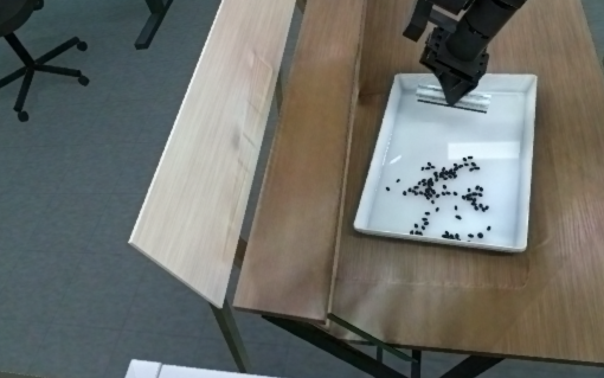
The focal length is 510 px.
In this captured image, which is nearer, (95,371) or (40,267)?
(95,371)

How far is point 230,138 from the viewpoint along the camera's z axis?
0.832 metres

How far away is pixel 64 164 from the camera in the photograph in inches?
91.80

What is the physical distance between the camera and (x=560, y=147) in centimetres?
88.7

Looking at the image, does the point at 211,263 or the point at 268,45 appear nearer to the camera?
the point at 211,263

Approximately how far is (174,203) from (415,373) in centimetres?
48.2

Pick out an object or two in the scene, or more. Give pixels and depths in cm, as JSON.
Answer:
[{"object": "silver aluminium profile bar", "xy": [471, 103], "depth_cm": 90.2}, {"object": "white tray", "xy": [407, 122], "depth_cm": 99.3}]

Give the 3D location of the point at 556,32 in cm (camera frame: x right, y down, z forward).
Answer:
(51.0, -31.4, 107.2)

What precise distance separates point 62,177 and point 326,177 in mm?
1868

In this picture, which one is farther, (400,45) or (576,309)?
(400,45)

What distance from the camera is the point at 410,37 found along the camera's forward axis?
2.583 ft

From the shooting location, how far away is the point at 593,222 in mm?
787

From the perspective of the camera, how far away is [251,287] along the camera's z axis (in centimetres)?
68.9

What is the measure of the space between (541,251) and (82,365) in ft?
4.868

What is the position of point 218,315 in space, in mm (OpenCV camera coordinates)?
(-167, 252, 986)

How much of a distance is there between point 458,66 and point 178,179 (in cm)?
46.4

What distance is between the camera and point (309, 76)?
96.1 cm

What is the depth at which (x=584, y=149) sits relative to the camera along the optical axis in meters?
0.874
